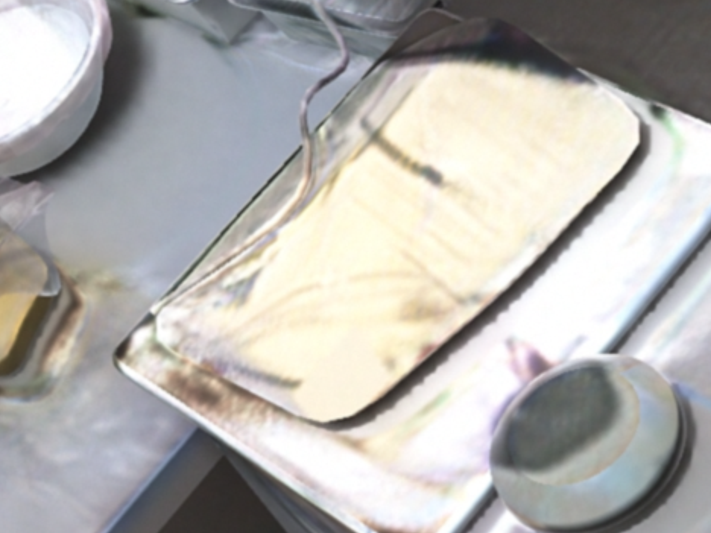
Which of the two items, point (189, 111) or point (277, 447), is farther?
point (189, 111)

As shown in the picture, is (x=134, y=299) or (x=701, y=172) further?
(x=134, y=299)

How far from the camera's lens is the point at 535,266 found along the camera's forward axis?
6.783 ft

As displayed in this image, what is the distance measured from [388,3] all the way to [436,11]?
0.17 meters

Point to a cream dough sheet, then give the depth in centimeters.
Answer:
(397,161), 213.9 centimeters

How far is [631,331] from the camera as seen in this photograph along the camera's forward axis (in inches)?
79.91

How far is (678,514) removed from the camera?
1.94m

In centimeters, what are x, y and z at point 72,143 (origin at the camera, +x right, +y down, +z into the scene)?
(-17.9, -7.8, 242.7)

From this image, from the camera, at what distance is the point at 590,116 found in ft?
6.88

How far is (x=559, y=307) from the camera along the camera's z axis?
6.700 feet

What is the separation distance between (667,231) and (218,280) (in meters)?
0.27

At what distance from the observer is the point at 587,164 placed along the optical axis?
2.08 m

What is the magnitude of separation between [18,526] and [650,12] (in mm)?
481

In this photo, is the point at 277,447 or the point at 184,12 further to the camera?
the point at 184,12

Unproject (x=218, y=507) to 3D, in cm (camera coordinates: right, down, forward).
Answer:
(-8.7, 15.3, 242.5)

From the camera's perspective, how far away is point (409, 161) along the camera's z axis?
2134 millimetres

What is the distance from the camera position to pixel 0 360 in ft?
7.63

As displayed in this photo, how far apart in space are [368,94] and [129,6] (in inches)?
14.06
